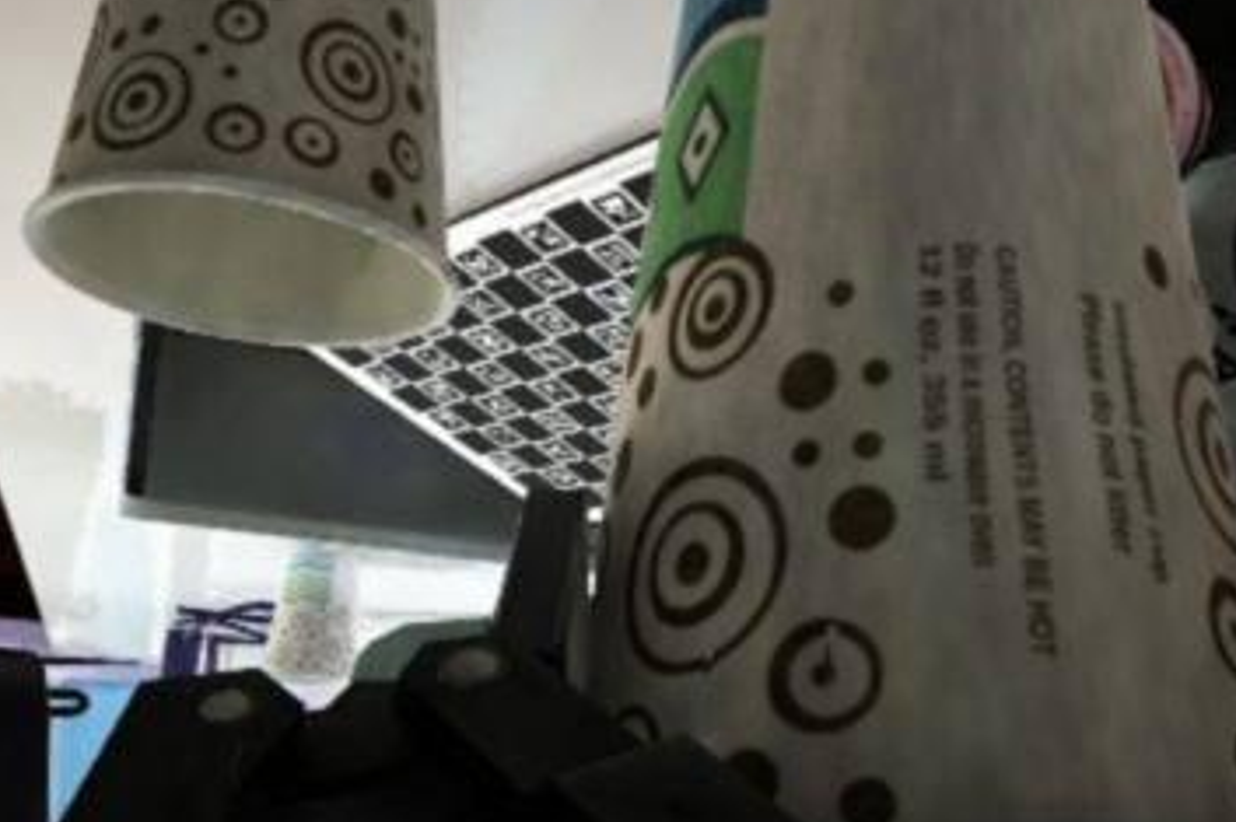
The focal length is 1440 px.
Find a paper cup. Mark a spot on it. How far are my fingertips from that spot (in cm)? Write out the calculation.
Where the fingertips would meet: pixel (903, 543), depth ≈ 17.2 cm
Paper cup: pixel (316, 8), depth ≈ 28.3 cm
Forward = object depth - fingertip depth = 28.3 - 17.2 = 11.1 cm
Right of the fingertips ≈ -9.9 cm
Down from the fingertips ≈ -10.6 cm
Total distance = sqrt(forward^2 + right^2 + down^2) = sqrt(11.1^2 + (-9.9)^2 + (-10.6)^2) = 18.3 cm
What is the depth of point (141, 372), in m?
1.184
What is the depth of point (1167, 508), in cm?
13.5
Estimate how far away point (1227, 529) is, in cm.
14.2
